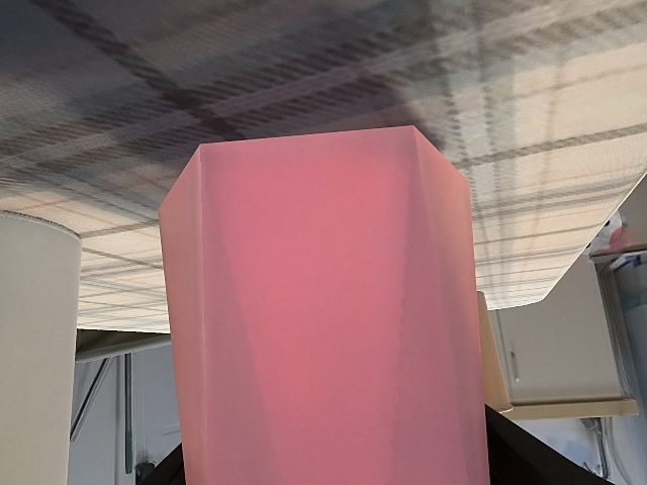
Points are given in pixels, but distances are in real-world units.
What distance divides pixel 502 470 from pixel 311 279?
0.050 metres

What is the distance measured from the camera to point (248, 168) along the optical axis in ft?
0.271

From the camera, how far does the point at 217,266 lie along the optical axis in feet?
0.265

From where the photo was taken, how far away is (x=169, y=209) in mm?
104

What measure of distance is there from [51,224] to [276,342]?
0.105m

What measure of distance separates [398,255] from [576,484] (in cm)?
4.2

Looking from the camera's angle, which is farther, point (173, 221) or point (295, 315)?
point (173, 221)

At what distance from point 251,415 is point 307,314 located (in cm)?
1.8

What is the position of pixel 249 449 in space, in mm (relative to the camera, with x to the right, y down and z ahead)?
(-12, 32, 76)

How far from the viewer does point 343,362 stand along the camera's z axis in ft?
0.250

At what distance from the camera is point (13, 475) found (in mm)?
127

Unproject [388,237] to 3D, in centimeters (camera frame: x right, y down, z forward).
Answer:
(1.1, -0.1, 8.0)

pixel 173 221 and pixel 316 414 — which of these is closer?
pixel 316 414

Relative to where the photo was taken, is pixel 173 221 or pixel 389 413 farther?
pixel 173 221

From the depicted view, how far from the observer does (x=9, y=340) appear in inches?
5.16

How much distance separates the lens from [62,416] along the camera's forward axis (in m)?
0.146

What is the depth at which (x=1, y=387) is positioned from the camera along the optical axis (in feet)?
0.418
